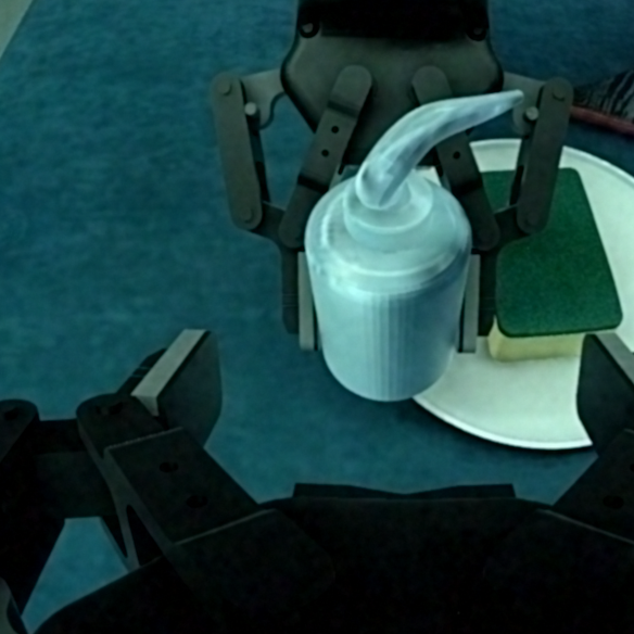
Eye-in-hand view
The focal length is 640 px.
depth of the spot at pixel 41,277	0.374 m.
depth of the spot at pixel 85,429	0.101 m.
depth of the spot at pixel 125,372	0.338 m.
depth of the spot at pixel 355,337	0.214 m.
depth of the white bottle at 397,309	0.194 m.
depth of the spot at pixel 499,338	0.301 m.
